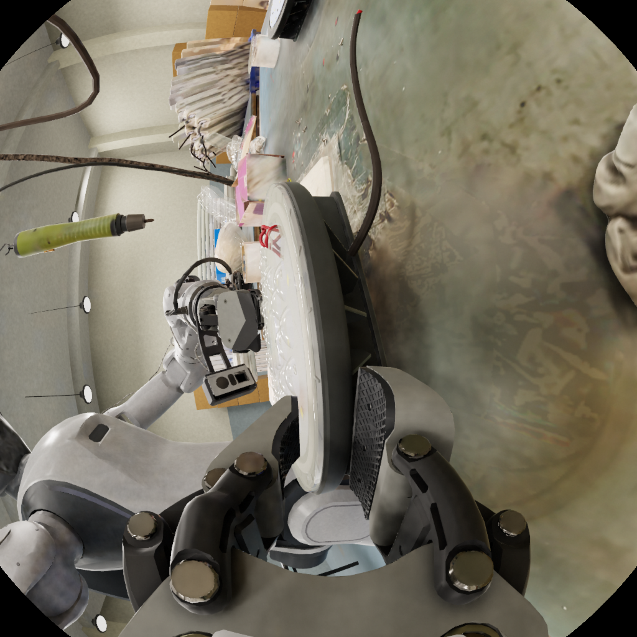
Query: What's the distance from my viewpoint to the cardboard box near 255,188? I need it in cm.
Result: 39.6
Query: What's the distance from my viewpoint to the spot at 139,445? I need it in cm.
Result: 37.8
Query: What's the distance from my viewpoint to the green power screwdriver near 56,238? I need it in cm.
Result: 27.4
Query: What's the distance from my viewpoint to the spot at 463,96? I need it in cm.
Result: 9.8
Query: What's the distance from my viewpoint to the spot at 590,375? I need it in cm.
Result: 6.7
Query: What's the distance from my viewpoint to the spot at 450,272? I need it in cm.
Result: 13.7
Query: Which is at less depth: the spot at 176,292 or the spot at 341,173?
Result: spot at 341,173
